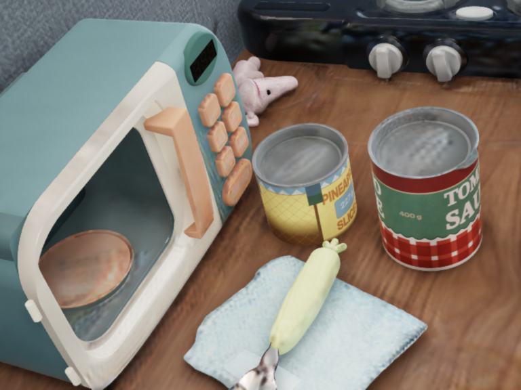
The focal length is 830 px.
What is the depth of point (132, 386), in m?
0.52
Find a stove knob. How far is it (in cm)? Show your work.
Pixel: (391, 59)
Opposite edges: (376, 44), (394, 73)
Size in pixels = √((394 − 376)² + (73 − 44)²) = 34 px
True size ≈ 2.9 cm
Distance from the camera = focal length × true size / size in pixels = 830 × 2.9 / 34 = 70.8 cm
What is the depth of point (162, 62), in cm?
51.1
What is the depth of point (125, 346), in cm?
51.1
